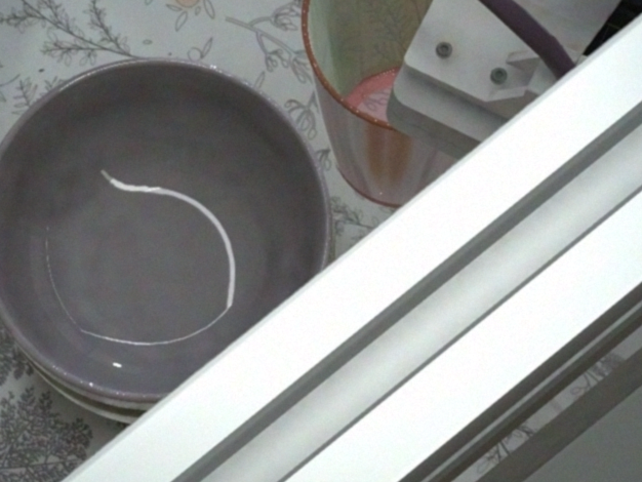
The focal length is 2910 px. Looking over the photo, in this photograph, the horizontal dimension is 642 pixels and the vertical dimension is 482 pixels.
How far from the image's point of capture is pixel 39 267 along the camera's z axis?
1.310m

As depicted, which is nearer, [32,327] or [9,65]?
[32,327]

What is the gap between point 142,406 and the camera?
1252 mm

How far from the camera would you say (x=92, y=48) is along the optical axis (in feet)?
4.577

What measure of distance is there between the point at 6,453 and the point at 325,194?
0.675 feet

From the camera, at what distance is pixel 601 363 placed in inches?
52.83

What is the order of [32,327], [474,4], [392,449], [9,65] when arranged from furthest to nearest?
[9,65], [32,327], [474,4], [392,449]

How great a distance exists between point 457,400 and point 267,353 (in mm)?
27

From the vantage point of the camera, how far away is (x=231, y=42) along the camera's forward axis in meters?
1.392

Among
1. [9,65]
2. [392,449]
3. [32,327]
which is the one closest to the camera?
[392,449]

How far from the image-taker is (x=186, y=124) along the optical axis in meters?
1.320

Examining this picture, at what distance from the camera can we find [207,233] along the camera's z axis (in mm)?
1322

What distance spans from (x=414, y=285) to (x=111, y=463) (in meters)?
0.048

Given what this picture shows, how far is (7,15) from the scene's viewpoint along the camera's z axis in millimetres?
1402

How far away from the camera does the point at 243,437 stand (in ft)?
1.311

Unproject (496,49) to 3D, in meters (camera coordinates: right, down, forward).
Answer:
(0.058, -0.063, 0.959)

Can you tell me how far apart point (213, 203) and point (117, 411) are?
0.112 meters

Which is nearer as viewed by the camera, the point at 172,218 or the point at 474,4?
the point at 474,4

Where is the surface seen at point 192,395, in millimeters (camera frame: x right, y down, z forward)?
(-17, 21, 393)

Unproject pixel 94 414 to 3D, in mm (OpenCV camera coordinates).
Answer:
(-105, 80, 1347)

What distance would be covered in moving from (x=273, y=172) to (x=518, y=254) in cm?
90.8

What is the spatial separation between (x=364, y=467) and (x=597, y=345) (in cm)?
4.3
